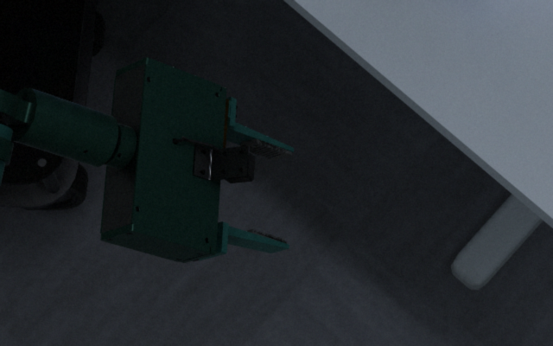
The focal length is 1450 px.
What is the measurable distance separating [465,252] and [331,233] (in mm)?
222

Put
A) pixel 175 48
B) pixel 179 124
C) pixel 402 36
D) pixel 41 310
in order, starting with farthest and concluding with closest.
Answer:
pixel 175 48
pixel 41 310
pixel 402 36
pixel 179 124

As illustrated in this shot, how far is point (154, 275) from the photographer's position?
235.4 centimetres

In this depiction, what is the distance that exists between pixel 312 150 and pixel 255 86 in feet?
0.491

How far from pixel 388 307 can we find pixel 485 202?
242 mm

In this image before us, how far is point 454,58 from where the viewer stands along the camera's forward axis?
1.667 metres

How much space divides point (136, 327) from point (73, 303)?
111mm

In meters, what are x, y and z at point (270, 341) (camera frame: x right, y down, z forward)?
(-0.010, 0.269, 2.316)

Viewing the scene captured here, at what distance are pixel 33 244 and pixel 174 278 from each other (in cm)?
24.1

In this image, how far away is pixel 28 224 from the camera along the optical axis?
7.820ft

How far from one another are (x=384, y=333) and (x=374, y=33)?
2.522ft

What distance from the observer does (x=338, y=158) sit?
7.938ft

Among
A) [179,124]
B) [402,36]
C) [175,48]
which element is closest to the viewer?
[179,124]

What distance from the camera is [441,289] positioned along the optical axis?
7.689 ft

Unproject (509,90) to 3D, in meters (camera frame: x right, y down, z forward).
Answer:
(0.266, -0.094, 1.653)

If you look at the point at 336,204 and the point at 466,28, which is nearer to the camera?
the point at 466,28

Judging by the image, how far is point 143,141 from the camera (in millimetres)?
1170

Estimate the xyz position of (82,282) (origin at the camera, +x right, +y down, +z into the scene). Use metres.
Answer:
(-0.315, 0.178, 2.350)

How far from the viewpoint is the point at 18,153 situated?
2023 mm

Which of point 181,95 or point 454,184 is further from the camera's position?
point 454,184

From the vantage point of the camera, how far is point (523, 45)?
167.2cm

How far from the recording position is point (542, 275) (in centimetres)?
235.1
